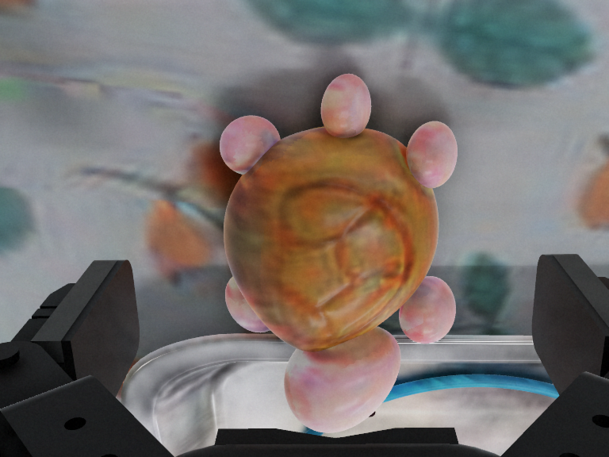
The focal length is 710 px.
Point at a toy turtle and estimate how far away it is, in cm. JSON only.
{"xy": [331, 243], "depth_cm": 15.0}
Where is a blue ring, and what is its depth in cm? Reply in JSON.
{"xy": [439, 383], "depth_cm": 22.4}
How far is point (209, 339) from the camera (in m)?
0.190
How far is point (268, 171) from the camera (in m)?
0.153
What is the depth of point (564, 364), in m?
0.132
